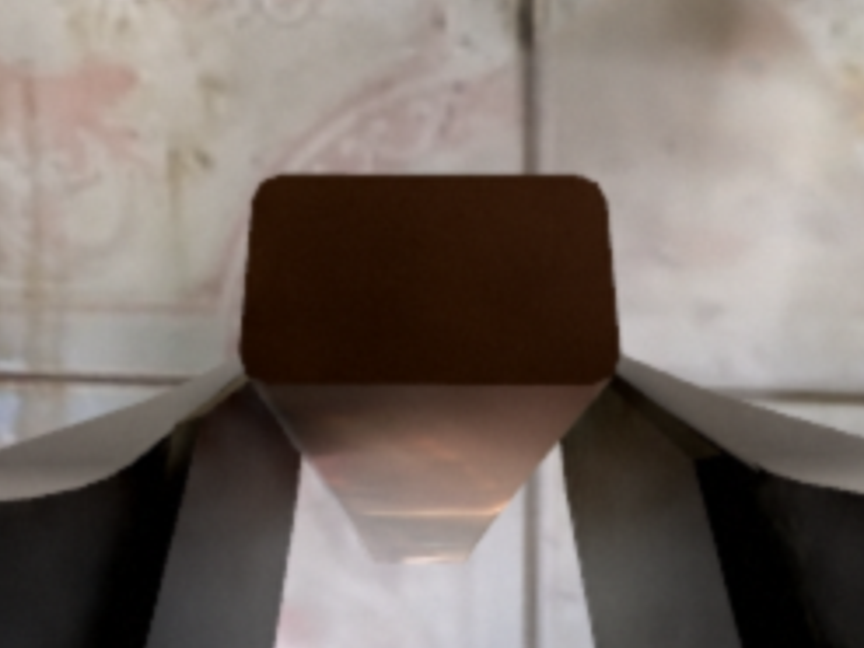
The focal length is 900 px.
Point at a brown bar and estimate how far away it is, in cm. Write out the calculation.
Location: (463, 324)
Opposite edges: (244, 369), (614, 369)
Apparent size = 614 - 244 = 370 px
Actual size ≈ 3.5 cm
Depth = focal length · actual size / apparent size = 900 · 3.5 / 370 = 8.5 cm
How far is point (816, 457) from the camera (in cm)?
6.1
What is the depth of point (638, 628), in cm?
8.3
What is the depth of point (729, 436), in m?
0.067
